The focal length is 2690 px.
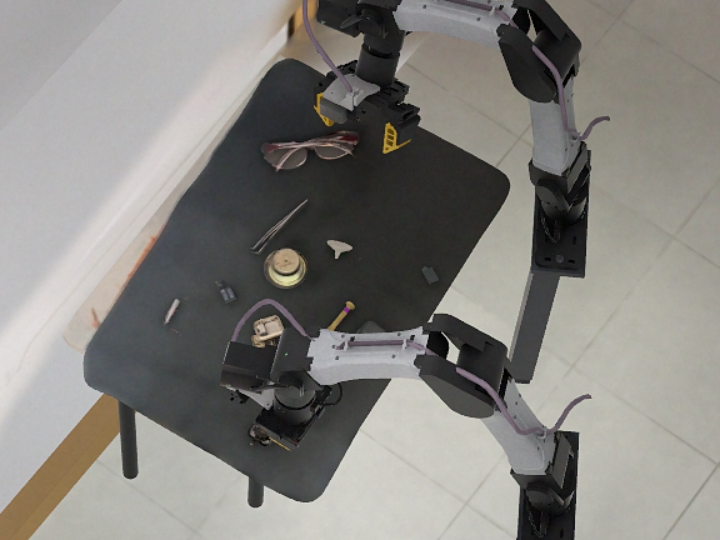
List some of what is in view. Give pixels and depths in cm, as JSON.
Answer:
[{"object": "round beige cylinder", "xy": [288, 270], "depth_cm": 393.7}, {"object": "eyeglasses", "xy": [274, 153], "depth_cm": 404.8}]

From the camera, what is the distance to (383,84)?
151.33 inches

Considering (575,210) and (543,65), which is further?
(575,210)

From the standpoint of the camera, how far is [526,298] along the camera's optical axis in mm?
4263

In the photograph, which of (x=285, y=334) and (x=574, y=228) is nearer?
(x=285, y=334)

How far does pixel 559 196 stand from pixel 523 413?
44.5 cm

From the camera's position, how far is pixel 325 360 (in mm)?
3532

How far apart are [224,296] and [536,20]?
635 mm

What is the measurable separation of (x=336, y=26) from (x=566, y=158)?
1.239ft

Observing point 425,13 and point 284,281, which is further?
point 284,281

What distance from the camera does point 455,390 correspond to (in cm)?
345.4

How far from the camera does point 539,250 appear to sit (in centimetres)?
397.6

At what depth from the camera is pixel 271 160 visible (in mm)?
4044

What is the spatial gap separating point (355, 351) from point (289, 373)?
0.102 metres

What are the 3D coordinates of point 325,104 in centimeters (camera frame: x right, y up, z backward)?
(-4.9, 23.4, -380.7)

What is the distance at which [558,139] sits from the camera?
12.479 feet

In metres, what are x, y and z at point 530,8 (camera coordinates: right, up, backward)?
(0.230, 0.354, -3.640)

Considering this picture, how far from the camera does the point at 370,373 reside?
3522 millimetres
